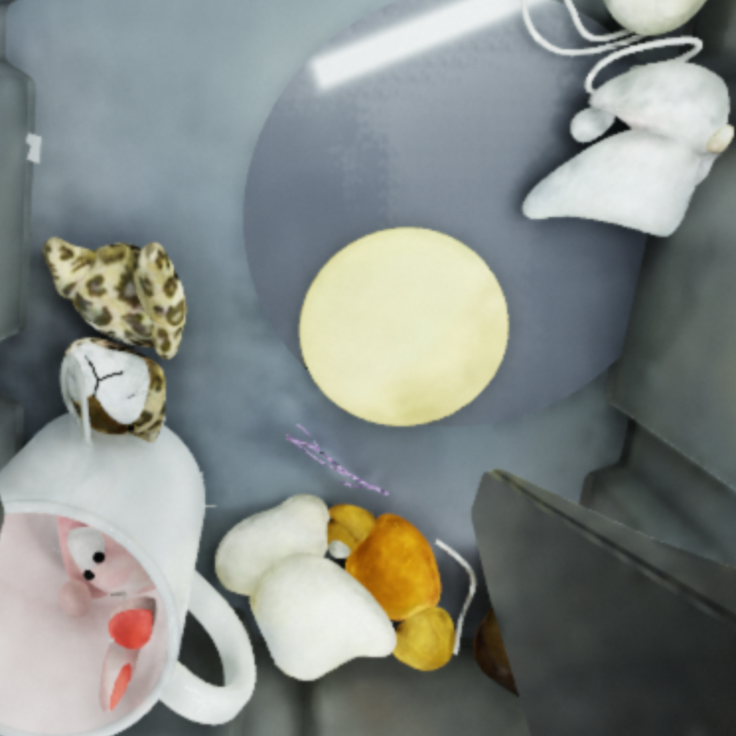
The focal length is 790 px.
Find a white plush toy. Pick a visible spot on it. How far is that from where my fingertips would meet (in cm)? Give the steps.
Where the fingertips would meet: pixel (237, 489), depth ≈ 12.2 cm
White plush toy: pixel (312, 600), depth ≈ 27.0 cm
Forward = object depth - fingertip depth = 27.0 - 12.2 = 14.8 cm
Right of the fingertips ≈ 2.2 cm
Down from the fingertips ≈ 6.9 cm
Distance = √(forward² + right² + down²) = √(14.8² + 2.2² + 6.9²) = 16.5 cm
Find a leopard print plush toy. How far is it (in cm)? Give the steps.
Position in the image: (127, 296)
Opposite edges: (110, 336), (115, 244)
Size in the image = √((115 - 110)² + (336 - 244)²) = 92 px
Real size ≈ 3.1 cm
Depth = focal length × real size / size in the image = 790 × 3.1 / 92 = 26.6 cm
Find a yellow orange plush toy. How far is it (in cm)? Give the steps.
Position in the image: (405, 573)
Opposite edges: (376, 519), (457, 652)
Size in the image = √((457 - 376)² + (652 - 519)²) = 156 px
Real size ≈ 5.3 cm
Depth = focal length × real size / size in the image = 790 × 5.3 / 156 = 26.8 cm
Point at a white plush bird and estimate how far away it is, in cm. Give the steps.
Position in the image: (642, 164)
Opposite edges: (580, 110), (706, 175)
Size in the image = √((706 - 580)² + (175 - 110)²) = 142 px
Real size ≈ 4.2 cm
Depth = focal length × real size / size in the image = 790 × 4.2 / 142 = 23.4 cm
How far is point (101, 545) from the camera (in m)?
0.256
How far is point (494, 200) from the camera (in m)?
0.271
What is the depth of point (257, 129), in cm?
27.2
